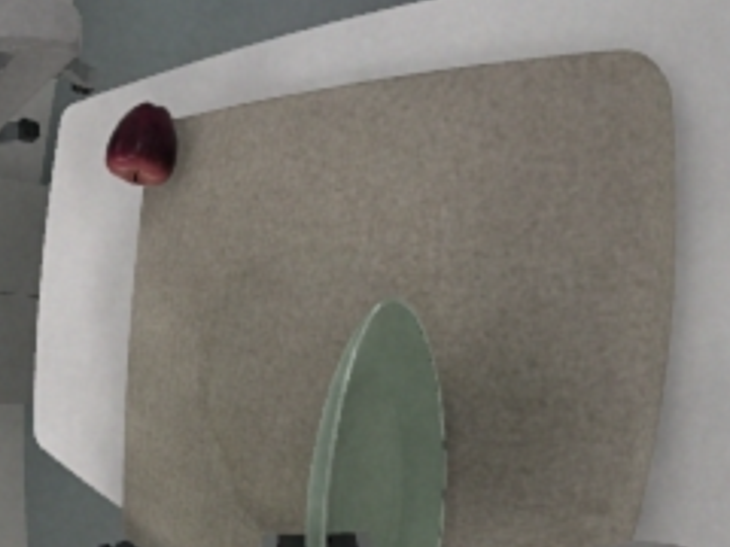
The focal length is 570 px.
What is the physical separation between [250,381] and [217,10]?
5.300 ft

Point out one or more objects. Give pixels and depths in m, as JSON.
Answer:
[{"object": "red apple", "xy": [150, 129], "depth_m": 0.457}, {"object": "green plate", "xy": [390, 460], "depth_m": 0.275}]

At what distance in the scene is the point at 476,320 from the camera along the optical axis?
0.33 m

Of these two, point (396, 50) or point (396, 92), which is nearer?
point (396, 92)

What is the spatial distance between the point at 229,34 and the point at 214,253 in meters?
1.41

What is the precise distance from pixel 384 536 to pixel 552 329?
0.463 feet

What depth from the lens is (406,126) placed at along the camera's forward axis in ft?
1.19

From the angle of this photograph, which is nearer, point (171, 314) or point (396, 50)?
point (396, 50)

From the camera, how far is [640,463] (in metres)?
0.28

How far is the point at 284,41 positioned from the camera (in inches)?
19.76

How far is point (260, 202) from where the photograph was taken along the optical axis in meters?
0.43

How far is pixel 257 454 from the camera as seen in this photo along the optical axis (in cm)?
42.1

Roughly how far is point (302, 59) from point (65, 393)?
1.847 ft

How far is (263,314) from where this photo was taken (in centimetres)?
42.5

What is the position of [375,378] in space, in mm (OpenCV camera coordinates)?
(5, 49, 260)

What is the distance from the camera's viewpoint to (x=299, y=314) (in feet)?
1.33

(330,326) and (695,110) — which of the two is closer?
(695,110)

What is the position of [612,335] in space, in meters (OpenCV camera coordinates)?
(0.134, 0.035, 0.286)
